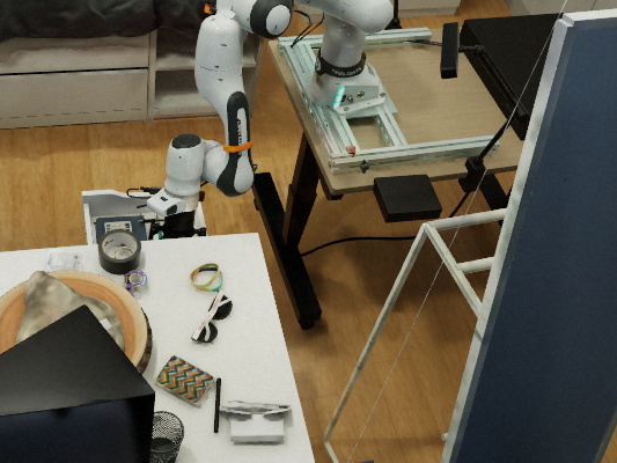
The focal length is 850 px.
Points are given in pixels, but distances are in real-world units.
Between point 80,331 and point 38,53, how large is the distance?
188.2cm

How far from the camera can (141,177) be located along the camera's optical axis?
10.311 feet

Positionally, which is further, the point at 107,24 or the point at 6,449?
the point at 107,24

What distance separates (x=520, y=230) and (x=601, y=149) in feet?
0.65

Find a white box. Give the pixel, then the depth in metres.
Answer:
[271,423], 1.732 metres

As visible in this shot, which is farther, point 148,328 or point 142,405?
point 148,328

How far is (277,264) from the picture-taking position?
298.9cm

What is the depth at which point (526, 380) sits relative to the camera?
184.0 centimetres

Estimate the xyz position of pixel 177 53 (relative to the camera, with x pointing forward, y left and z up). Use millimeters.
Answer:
(3196, 495, 673)

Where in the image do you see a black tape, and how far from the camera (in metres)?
[132, 243], 1.967 metres

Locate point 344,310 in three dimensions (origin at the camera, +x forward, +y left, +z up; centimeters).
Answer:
(290.9, -12.3, -27.2)

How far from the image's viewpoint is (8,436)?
127.0 centimetres

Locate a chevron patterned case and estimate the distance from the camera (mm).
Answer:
[192, 380], 1776 mm

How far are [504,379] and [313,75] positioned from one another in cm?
100.9

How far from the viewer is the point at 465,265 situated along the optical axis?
1.76 m

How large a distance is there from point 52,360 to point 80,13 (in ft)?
5.98

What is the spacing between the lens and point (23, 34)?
9.206ft

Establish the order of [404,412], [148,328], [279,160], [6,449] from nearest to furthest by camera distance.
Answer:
[6,449], [148,328], [404,412], [279,160]

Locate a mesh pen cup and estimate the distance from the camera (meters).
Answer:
[160,448], 1.678 meters

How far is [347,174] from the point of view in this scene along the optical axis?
2280 mm

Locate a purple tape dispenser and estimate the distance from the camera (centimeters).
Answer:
(140, 285), 189.7 centimeters

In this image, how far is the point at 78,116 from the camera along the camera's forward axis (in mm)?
3215
